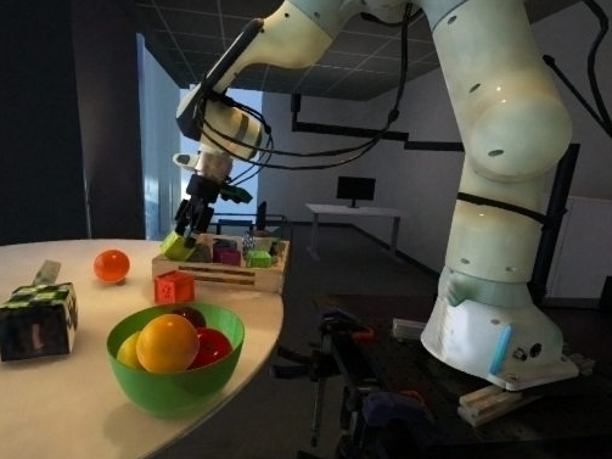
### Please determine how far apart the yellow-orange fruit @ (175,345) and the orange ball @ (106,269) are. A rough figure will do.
46 cm.

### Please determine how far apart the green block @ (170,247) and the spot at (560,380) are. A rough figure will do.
73 cm.

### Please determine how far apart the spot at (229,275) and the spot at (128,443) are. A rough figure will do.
40 cm.

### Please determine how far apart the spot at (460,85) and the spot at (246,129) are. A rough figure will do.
39 cm.

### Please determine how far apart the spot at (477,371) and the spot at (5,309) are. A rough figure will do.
65 cm.

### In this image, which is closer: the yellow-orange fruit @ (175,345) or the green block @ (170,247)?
The yellow-orange fruit.

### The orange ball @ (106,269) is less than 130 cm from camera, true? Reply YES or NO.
YES.

